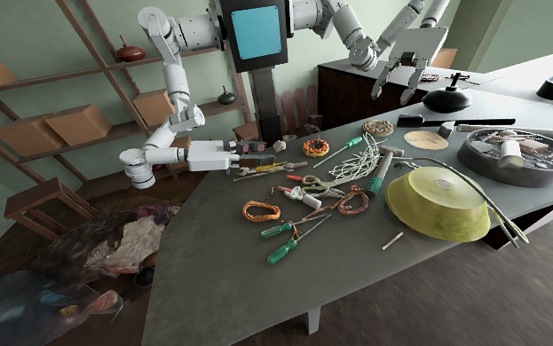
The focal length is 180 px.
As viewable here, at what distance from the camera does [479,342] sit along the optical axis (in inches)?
31.81

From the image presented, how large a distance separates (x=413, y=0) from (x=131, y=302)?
2.122 m

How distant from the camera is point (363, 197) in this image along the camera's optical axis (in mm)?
548

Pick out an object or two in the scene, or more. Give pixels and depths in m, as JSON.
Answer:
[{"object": "small green screwdriver", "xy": [280, 228], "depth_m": 0.494}, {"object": "brown copper wire coil", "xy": [357, 192], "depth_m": 0.566}, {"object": "yellow green round housing", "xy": [415, 195], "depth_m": 0.434}, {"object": "black rounded vessel", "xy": [454, 100], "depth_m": 0.823}]

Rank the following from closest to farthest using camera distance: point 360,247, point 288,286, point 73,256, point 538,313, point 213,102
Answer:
point 288,286 → point 360,247 → point 538,313 → point 73,256 → point 213,102

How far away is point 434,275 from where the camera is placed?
3.355 feet

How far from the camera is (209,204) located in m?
0.622

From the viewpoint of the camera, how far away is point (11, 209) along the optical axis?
122.7cm

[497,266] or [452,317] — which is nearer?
[452,317]

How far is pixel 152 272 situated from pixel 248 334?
3.746 ft

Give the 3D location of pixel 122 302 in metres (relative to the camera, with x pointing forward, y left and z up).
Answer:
(1.104, 0.961, -0.814)

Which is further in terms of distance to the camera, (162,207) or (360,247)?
(162,207)

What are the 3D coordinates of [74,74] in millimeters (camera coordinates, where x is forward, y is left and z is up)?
(1265, 1456, 700)

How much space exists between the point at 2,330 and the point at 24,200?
0.813m

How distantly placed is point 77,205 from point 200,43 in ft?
5.484

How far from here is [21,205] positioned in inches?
49.22

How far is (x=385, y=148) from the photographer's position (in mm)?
692

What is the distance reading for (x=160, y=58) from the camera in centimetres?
137.3
